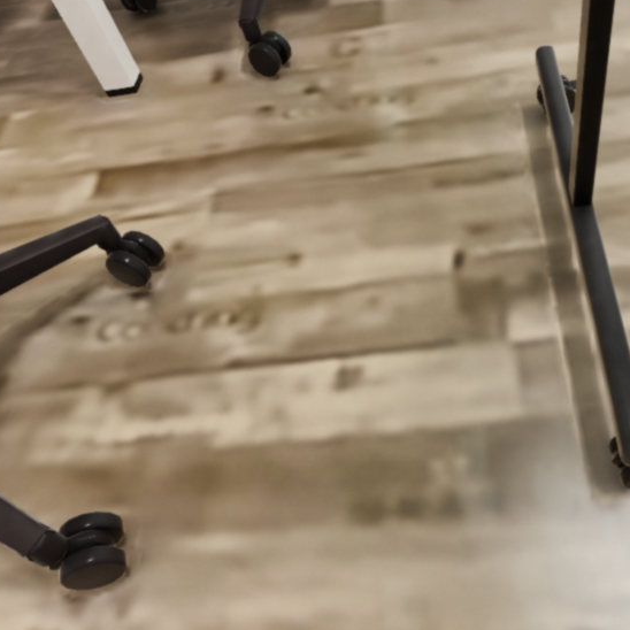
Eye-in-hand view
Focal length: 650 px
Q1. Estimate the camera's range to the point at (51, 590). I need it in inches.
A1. ~25.5 inches.

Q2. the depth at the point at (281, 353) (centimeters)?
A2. ~74.6 centimeters.

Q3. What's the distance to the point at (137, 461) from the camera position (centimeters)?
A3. ~71.0 centimeters.

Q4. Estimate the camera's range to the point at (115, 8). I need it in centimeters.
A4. ~139.7 centimeters.

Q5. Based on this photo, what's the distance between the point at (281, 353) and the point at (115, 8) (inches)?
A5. ~39.3 inches.

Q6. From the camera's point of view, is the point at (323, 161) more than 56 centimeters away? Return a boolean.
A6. True

